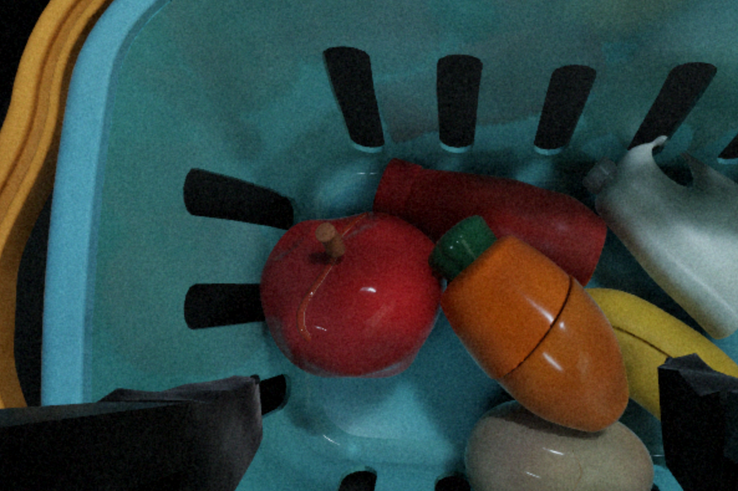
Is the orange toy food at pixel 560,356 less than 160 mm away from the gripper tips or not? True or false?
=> true
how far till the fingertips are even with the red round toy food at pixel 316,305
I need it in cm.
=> approximately 11 cm
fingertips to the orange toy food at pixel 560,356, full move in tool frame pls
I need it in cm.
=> 3 cm to the right, 4 cm down, 10 cm forward
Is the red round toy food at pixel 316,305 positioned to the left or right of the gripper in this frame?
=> left
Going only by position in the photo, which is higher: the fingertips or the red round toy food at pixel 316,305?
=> the red round toy food at pixel 316,305
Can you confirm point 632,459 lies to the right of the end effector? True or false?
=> true
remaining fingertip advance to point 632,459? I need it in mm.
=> approximately 117 mm
